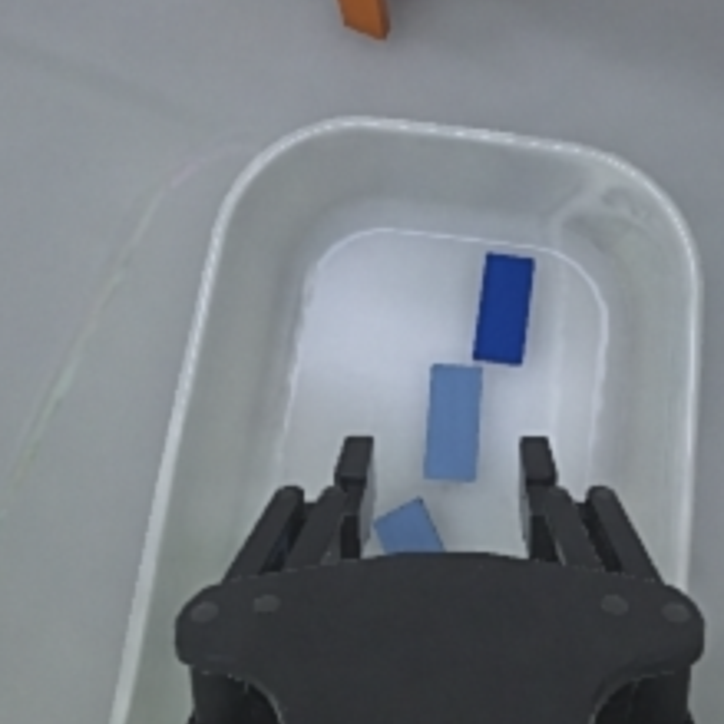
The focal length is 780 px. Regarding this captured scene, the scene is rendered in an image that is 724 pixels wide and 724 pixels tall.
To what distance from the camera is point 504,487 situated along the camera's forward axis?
0.983 feet

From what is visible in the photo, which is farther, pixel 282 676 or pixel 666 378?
pixel 666 378

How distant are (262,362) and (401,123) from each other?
106mm

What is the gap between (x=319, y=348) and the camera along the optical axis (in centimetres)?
31.3

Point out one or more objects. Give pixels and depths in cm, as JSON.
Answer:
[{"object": "light blue domino", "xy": [441, 414], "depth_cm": 29.7}, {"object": "dark blue domino", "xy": [500, 342], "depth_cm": 29.7}]

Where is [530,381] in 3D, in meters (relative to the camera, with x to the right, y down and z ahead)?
(0.066, 0.007, 0.302)

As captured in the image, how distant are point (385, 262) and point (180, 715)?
0.17 meters

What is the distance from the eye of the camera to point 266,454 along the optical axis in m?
0.31

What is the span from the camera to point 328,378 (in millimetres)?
312

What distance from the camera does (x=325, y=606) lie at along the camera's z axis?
0.467 ft

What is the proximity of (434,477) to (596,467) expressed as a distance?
0.203 ft

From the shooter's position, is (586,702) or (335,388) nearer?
(586,702)

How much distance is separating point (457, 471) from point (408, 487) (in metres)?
0.02

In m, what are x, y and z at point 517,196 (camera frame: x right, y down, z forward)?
(0.060, -0.063, 0.287)

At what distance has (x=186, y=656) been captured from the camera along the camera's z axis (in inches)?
5.38

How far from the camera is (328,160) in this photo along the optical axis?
0.28 metres

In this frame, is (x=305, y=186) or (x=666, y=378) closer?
(x=666, y=378)

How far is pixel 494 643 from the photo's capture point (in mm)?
131
